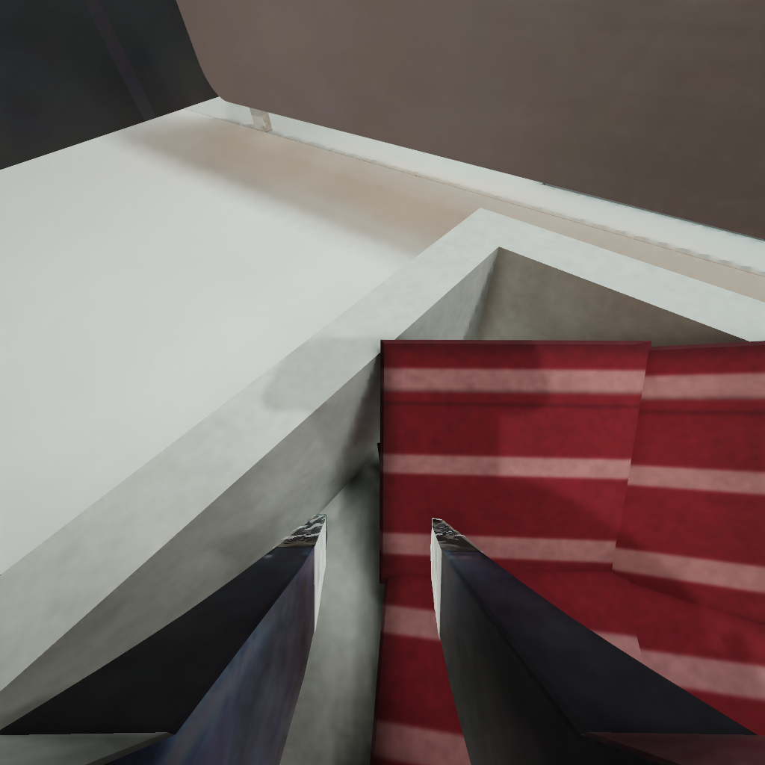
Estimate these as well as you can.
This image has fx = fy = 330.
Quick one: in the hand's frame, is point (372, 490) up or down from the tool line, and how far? 1cm down.
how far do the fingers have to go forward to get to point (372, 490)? 5cm.
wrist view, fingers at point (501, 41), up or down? Up.
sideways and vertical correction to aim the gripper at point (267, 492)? 3cm to the left / 1cm up.
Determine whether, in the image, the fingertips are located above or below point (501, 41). Below.
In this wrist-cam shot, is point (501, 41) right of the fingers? Yes.
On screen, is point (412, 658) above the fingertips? No.
